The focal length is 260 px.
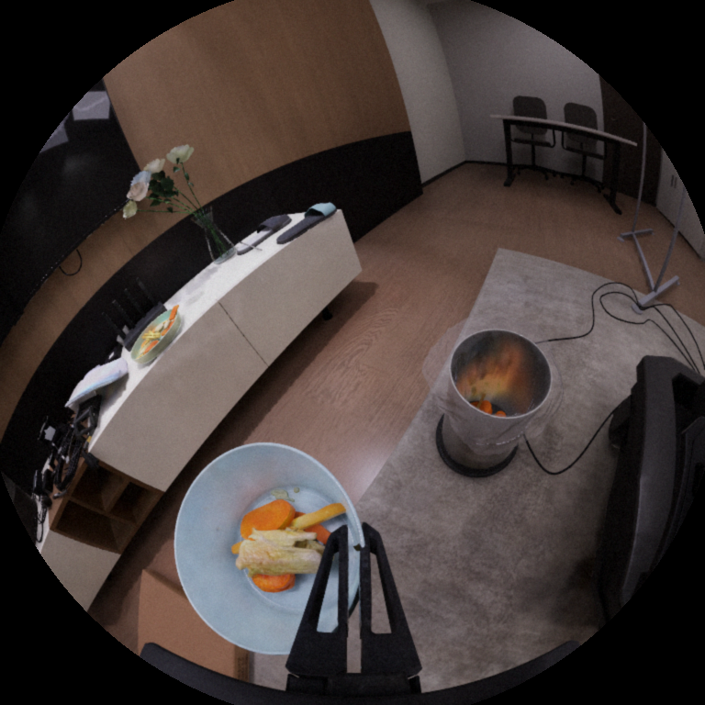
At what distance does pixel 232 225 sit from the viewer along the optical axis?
90.8cm

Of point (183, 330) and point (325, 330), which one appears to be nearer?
point (183, 330)

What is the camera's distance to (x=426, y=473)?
22.30 inches

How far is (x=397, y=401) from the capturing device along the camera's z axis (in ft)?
2.399

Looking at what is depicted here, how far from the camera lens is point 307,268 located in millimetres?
821

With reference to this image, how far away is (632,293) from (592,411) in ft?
2.662

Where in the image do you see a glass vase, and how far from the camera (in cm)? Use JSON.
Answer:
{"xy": [217, 250], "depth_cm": 78.9}

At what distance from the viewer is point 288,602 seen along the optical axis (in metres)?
0.097

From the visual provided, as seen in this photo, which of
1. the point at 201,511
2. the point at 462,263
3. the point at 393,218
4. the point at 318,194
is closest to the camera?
the point at 201,511

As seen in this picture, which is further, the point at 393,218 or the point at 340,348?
the point at 393,218

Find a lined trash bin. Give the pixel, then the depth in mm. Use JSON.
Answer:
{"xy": [520, 381], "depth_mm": 452}

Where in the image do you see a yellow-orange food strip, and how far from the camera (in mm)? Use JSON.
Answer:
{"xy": [312, 517], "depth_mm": 126}

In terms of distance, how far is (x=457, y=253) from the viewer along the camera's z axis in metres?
1.171

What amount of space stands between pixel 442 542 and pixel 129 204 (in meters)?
1.244

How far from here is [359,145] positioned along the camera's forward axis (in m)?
1.245

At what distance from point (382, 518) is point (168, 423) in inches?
24.33

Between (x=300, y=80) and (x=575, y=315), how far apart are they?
1689 mm

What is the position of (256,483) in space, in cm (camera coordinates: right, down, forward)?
(-6.3, 8.6, 14.6)

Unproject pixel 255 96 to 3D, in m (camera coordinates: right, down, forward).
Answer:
(-0.433, -1.142, 0.673)

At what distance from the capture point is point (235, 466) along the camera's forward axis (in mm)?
136

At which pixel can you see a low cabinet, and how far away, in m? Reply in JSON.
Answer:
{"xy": [225, 366], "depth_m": 0.684}
